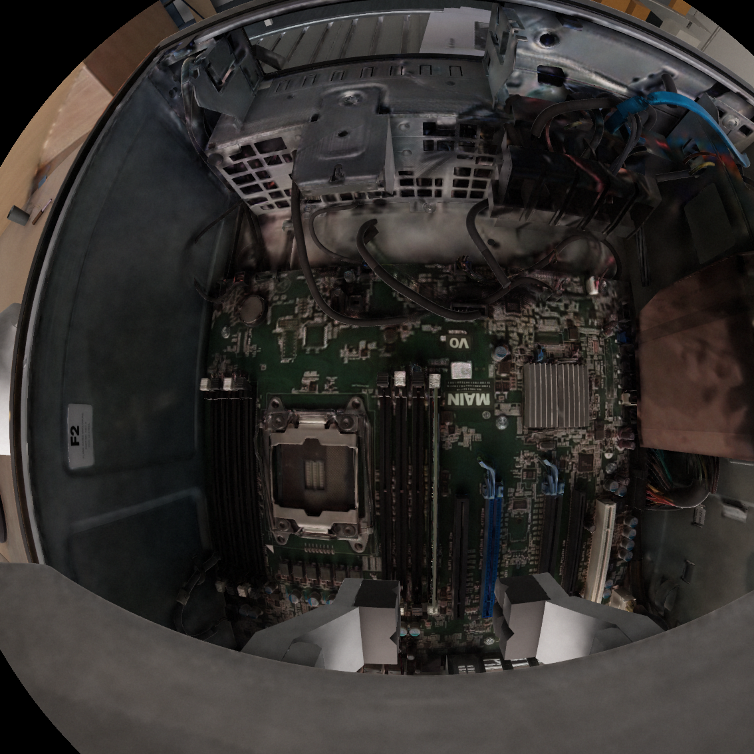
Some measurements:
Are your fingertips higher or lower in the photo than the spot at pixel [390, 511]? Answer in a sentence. In the photo, the fingertips appear lower than the spot at pixel [390, 511].
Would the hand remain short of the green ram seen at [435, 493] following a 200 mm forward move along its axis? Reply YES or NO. NO
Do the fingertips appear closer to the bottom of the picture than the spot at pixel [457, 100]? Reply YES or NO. YES.
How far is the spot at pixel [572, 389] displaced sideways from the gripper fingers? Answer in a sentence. I'd say 91 mm right.
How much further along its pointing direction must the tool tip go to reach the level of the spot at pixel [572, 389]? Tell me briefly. 117 mm from the fingertips.
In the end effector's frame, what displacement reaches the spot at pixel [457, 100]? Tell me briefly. Approximately 14 mm right, 232 mm up and 43 mm forward.
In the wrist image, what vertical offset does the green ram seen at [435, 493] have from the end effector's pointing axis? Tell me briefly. About 11 mm up.
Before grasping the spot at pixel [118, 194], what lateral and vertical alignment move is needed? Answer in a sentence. That's 168 mm left and 168 mm up.
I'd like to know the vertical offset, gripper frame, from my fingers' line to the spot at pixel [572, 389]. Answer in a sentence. Jog 69 mm up.
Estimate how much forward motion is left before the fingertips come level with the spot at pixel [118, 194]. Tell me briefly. Still 10 mm.
